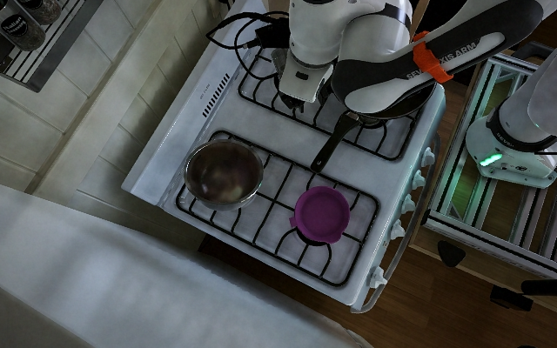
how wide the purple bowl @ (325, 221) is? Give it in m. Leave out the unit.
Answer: 0.127
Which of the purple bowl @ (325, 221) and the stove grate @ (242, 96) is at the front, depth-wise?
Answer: purple bowl
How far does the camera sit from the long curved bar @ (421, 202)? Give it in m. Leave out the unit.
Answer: 1.078
